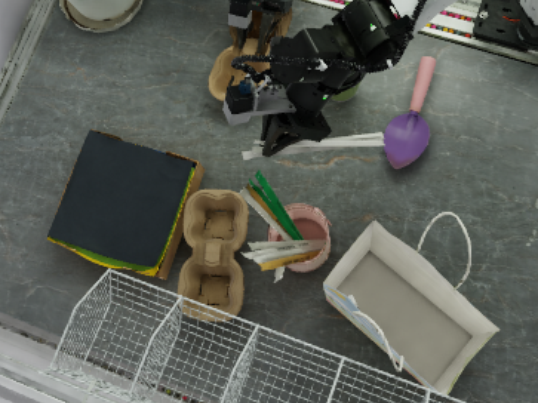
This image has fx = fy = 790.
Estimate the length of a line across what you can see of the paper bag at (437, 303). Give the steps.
Real span: about 22.6 cm
Endpoints: (364, 231), (481, 347)
Span in the image = sqrt((481 - 364)^2 + (347 - 231)^2) = 165 px
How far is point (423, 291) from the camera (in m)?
1.23
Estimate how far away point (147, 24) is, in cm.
147.3
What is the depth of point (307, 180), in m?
1.34
